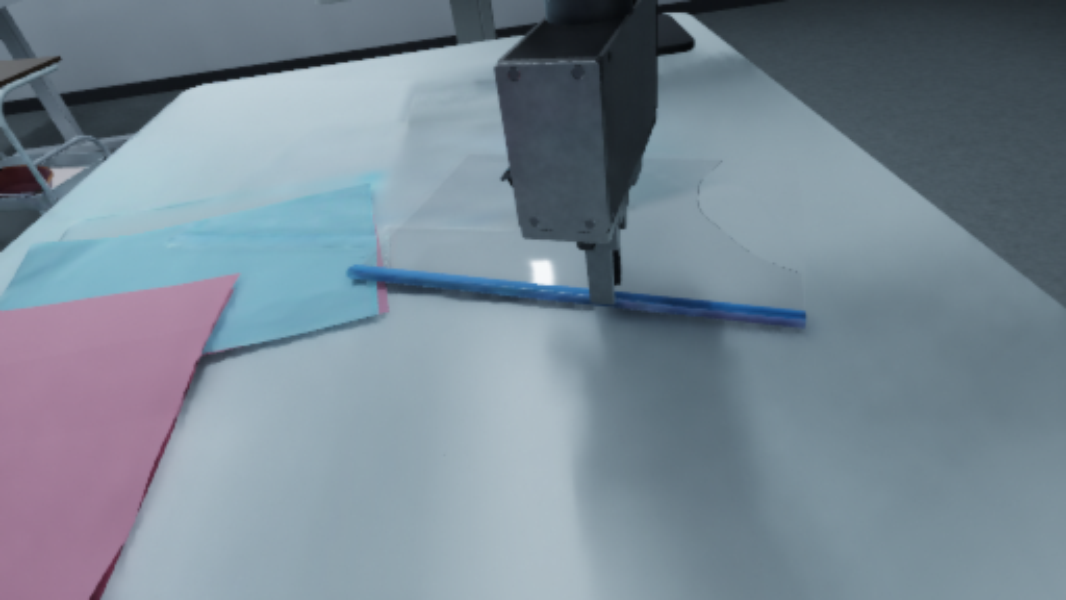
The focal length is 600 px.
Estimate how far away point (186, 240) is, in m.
0.54
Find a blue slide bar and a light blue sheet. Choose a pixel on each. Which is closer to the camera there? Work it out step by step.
Blue slide bar: pixel (565, 292), depth ~ 39.7 cm
Light blue sheet: pixel (307, 259), depth ~ 48.4 cm
Comparison: 39.7 < 48.4
Closer to the camera: blue slide bar
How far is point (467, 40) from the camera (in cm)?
171.8
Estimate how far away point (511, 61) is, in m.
0.24
